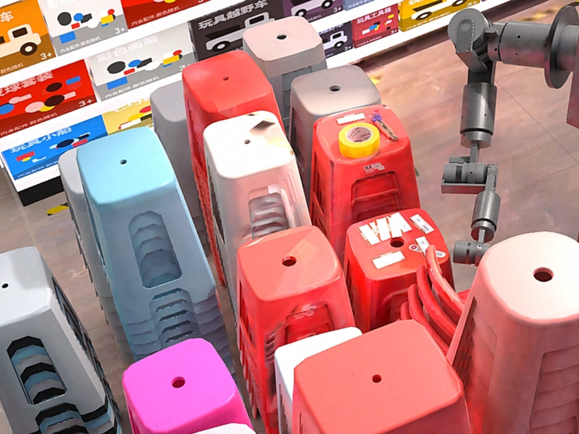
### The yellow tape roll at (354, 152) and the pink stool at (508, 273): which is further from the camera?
the yellow tape roll

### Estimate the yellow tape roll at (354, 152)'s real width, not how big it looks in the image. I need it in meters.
about 0.13 meters

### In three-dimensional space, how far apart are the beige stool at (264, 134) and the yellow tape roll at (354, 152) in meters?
about 0.29 meters

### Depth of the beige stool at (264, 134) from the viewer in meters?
about 2.85 meters

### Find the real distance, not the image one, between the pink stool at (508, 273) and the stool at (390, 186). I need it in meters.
about 1.13 meters

